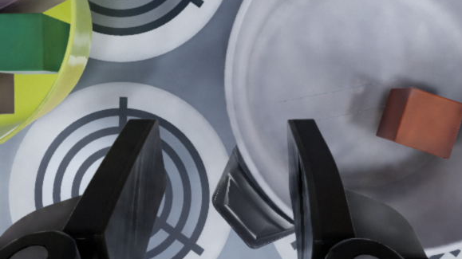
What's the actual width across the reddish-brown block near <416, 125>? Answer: 34 millimeters
